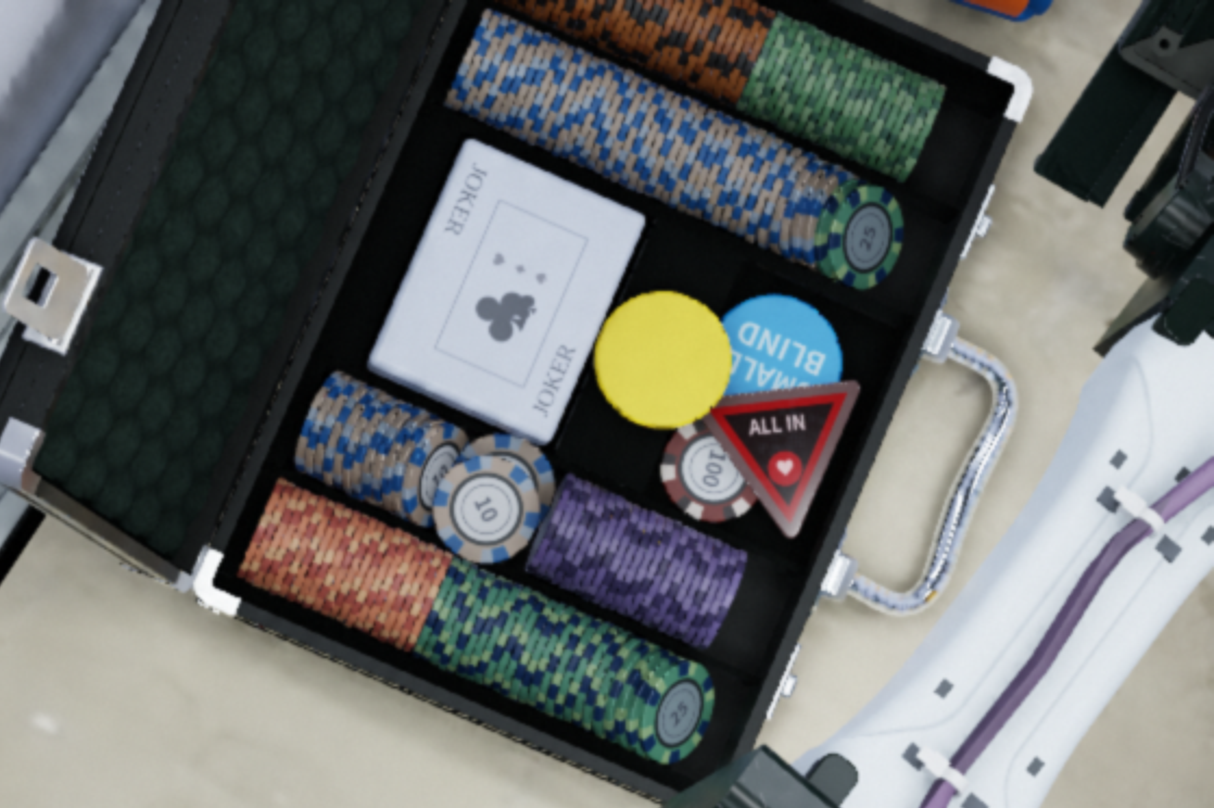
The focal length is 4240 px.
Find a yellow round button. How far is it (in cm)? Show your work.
Location: (678, 359)
Opposite edges: (663, 291), (663, 429)
Size in the image = 429 - 291 = 138 px
Physical size ≈ 5.1 cm
Depth = focal length · physical size / size in the image = 4240 · 5.1 / 138 = 156.7 cm
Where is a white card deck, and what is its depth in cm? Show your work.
Location: (544, 257)
Opposite edges: (456, 407), (557, 176)
Size in the image = √((557 - 456)² + (407 - 176)²) = 252 px
Physical size ≈ 9.2 cm
Depth = focal length · physical size / size in the image = 4240 · 9.2 / 252 = 154.8 cm
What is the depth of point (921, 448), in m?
1.579
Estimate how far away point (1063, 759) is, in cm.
115.9
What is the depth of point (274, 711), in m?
1.547
